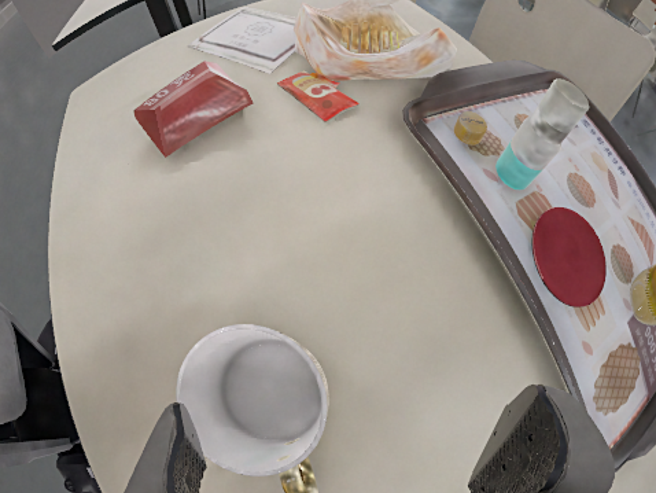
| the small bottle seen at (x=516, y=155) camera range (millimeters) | 199 |
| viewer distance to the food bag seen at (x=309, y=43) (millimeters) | 256 |
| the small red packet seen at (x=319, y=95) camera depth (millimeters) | 265 |
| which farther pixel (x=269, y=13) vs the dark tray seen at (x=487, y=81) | pixel (x=269, y=13) |
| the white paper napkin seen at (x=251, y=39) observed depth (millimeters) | 327 |
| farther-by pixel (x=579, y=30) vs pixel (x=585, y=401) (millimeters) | 145 |
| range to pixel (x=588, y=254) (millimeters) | 198 |
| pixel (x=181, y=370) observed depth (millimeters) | 135 |
